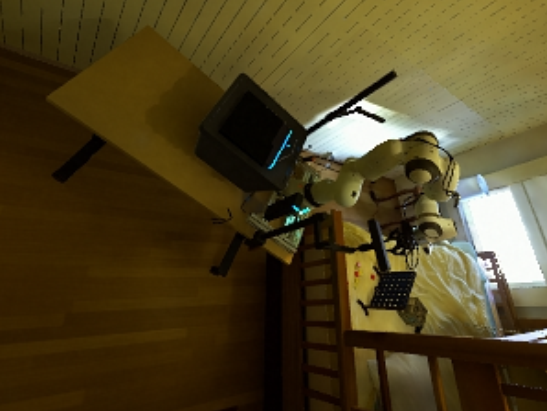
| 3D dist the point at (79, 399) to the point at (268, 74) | 204cm |
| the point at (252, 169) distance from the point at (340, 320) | 81cm |
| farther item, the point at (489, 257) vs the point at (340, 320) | The point at (489, 257) |
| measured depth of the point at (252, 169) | 119cm |
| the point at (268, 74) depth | 190cm |
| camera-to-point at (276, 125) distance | 129cm |
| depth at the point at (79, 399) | 157cm |
